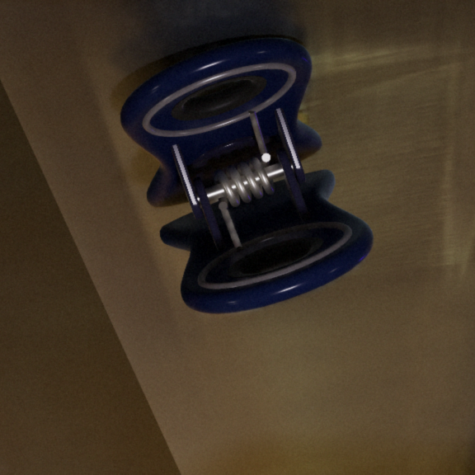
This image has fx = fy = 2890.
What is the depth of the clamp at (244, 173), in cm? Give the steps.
Physical size: about 4.3 cm
Endpoints: (202, 52), (289, 299)
Size in pixels = sqrt((289 - 202)^2 + (299 - 52)^2) = 262 px
Depth = focal length * physical size / size in pixels = 2890 * 4.3 / 262 = 47.4 cm
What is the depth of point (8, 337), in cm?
69.9
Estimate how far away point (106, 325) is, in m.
0.703
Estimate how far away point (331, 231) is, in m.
0.495
